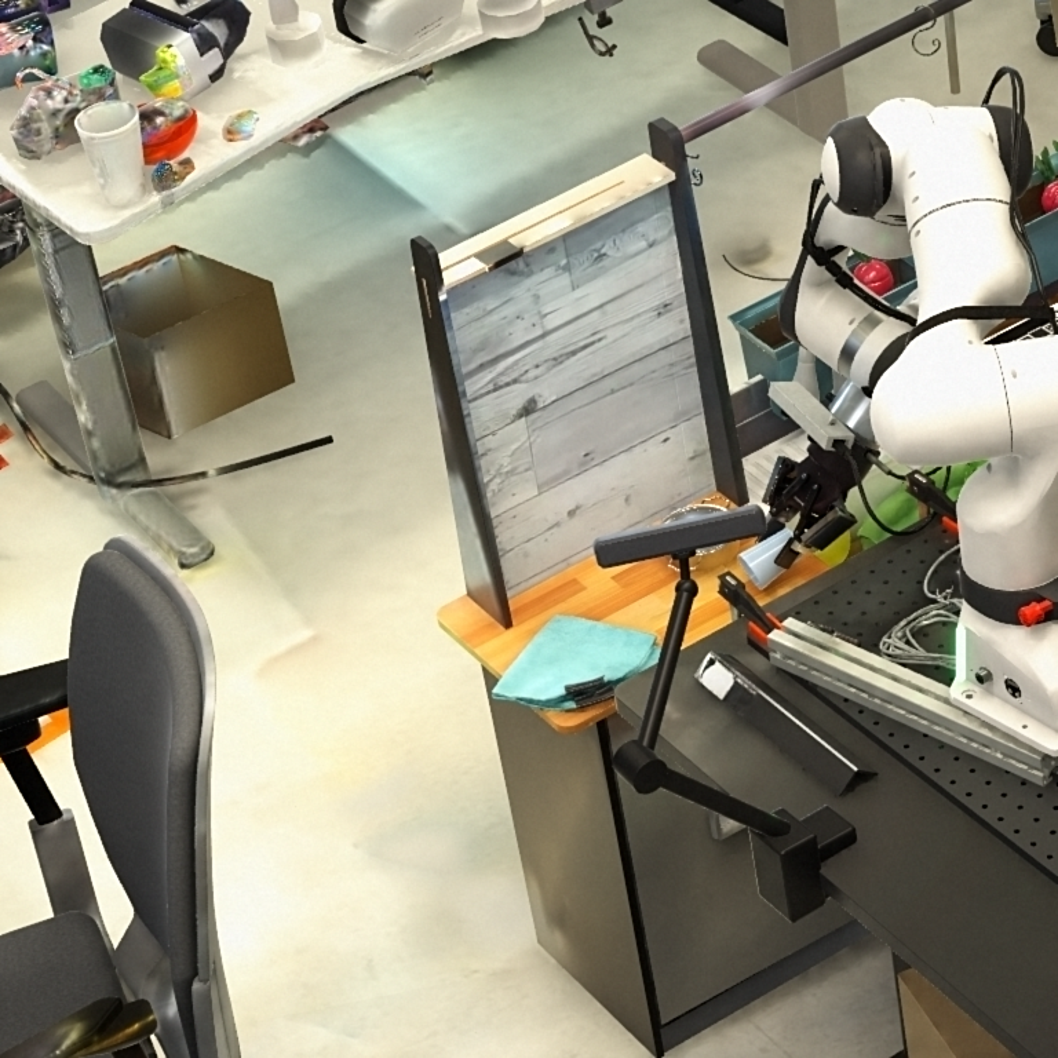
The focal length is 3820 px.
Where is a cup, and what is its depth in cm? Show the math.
Position in the image: (121, 170)
Edge pixels: (100, 102), (139, 199)
Size in the image = √((139 − 100)² + (199 − 102)²) = 105 px
True size ≈ 14.4 cm
Depth = focal length × true size ÷ size in the image = 3820 × 14.4 ÷ 105 = 523.9 cm
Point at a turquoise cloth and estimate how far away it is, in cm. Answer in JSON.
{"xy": [554, 660], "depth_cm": 437.8}
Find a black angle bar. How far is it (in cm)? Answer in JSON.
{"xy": [783, 712], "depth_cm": 399.5}
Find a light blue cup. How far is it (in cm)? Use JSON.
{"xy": [758, 572], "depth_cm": 439.8}
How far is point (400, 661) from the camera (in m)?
5.36
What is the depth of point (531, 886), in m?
4.79
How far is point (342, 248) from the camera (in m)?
6.24
